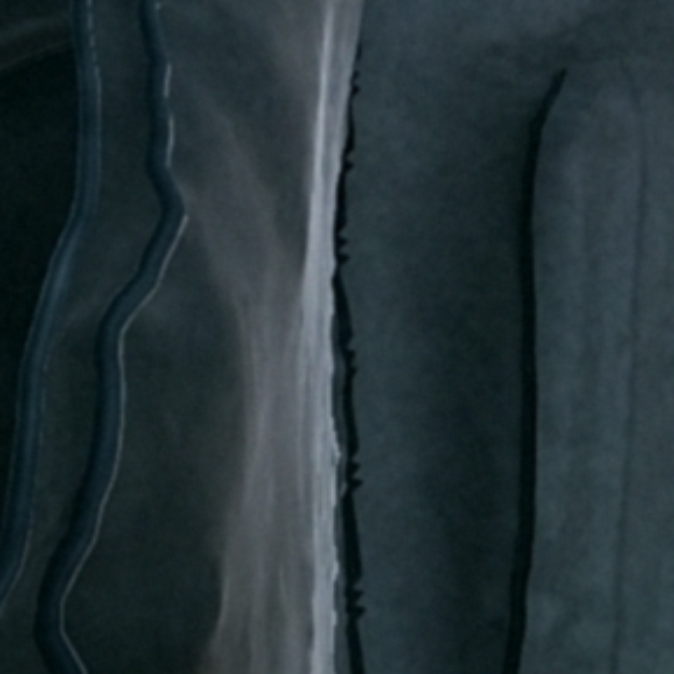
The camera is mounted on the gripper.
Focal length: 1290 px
Can you tell me whether pixel (183, 572) or pixel (535, 346) is closer to the camera?

pixel (183, 572)

How far is it from pixel (183, 572) over to pixel (257, 572)?

2.3 centimeters

quick q: pixel (38, 374) farther from cam than pixel (623, 122)? Answer yes or no.

no

